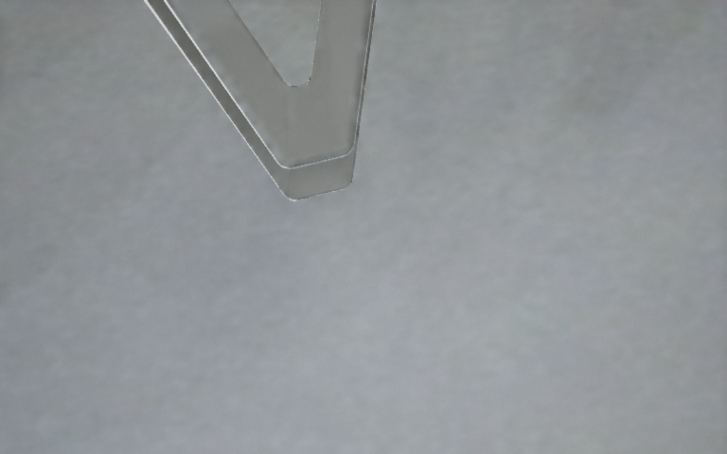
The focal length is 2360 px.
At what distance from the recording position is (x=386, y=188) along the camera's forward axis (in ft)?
1.854

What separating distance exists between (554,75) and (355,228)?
0.068 metres

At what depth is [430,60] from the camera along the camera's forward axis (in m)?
0.595

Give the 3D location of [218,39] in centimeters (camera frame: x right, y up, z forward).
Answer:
(-2.8, 3.6, 45.5)

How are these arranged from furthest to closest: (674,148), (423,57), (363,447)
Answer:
(423,57), (674,148), (363,447)

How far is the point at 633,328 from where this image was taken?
0.522m

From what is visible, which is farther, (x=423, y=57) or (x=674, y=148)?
(x=423, y=57)

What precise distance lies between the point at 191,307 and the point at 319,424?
49 millimetres

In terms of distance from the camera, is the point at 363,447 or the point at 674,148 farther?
the point at 674,148

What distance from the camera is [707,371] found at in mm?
511

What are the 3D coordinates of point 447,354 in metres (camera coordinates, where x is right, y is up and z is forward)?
(0.019, -0.028, 0.525)

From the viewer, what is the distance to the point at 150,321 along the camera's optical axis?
1.791 ft

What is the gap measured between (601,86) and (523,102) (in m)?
0.020

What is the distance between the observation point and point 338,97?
0.457 metres

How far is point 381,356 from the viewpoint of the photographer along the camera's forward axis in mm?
528

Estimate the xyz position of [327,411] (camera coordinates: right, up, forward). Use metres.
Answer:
(-0.008, -0.041, 0.519)

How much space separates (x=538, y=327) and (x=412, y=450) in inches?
1.69

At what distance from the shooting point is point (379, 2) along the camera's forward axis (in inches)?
24.18

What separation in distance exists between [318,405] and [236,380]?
21 mm

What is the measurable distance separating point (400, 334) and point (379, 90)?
0.272ft

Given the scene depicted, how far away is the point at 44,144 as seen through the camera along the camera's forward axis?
594 mm

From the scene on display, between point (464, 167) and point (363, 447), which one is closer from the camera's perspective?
point (363, 447)

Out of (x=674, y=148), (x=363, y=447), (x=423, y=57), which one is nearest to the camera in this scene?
(x=363, y=447)
